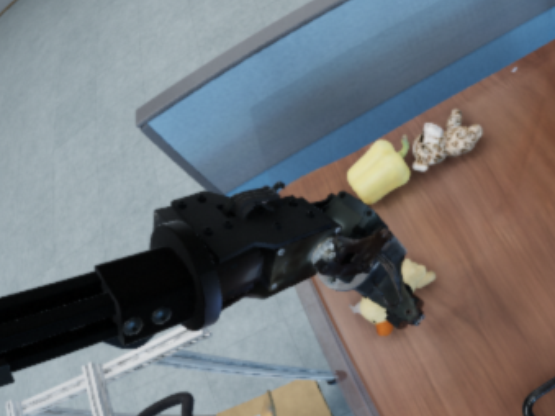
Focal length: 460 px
[request] Which one is more distant from the lens: point (524, 307) or the yellow bell pepper @ (392, 167)?
[reply] The yellow bell pepper @ (392, 167).
[request] how far the yellow bell pepper @ (392, 167) from the spotted leopard plush @ (436, 141)
I need it in inches.
[reply] Roughly 2.0in.
[request] depth of the spotted leopard plush @ (436, 141)
I need it in inches.
[reply] Roughly 16.3in.
[request] Could you check if point (365, 264) is closer to the camera than 7.5in?
[reply] No.
[request] depth from camera for point (437, 189)
I need it in inches.
[reply] Roughly 16.9in.
